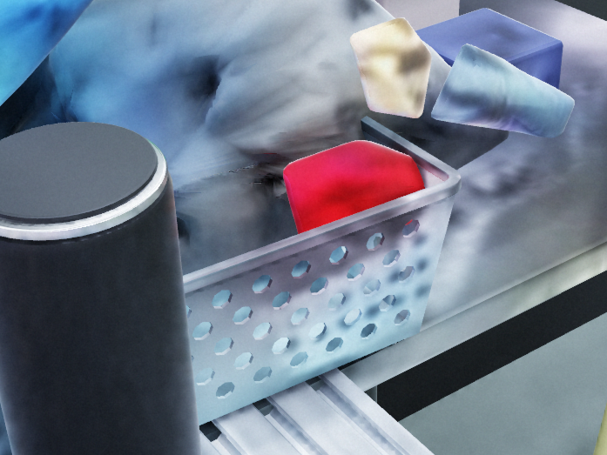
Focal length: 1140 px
the spot at pixel (311, 435) compared to the spot at pixel (83, 267), nearer:
the spot at pixel (83, 267)
the black cylinder at pixel (109, 344) range from camera:
375 mm
real distance the spot at pixel (244, 231) to the black cylinder at pixel (109, 344):
220 mm
distance from the spot at pixel (46, 29) to the spot at pixel (445, 337):
289 mm
the spot at pixel (46, 29) or the spot at pixel (244, 231) nearer camera:
the spot at pixel (46, 29)
